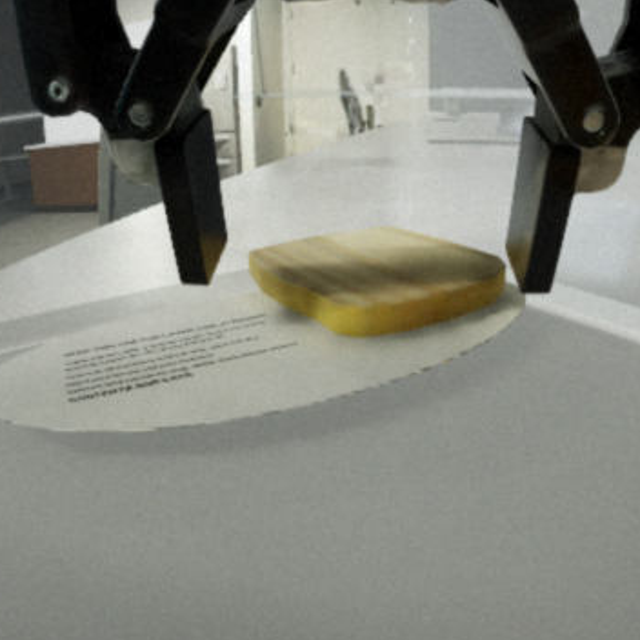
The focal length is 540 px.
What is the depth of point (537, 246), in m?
0.114
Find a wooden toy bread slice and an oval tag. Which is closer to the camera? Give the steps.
Wooden toy bread slice: pixel (404, 268), depth ~ 14.6 cm
Oval tag: pixel (106, 391), depth ~ 9.8 cm
Comparison: 9.8 < 14.6
Closer: oval tag
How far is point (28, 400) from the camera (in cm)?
9.3
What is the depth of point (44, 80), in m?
0.091
